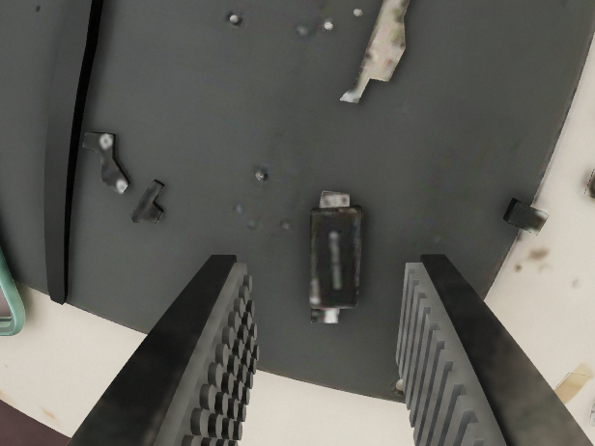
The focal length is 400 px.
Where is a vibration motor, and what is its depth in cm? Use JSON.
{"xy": [327, 292], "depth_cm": 10.2}
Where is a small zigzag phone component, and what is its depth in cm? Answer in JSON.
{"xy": [99, 139], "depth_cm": 8.9}
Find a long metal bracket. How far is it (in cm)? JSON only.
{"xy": [388, 25], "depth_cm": 8.0}
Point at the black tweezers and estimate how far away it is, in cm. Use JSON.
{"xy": [69, 94], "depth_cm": 8.1}
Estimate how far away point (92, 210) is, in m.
0.098
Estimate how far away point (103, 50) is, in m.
0.082
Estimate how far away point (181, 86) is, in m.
0.086
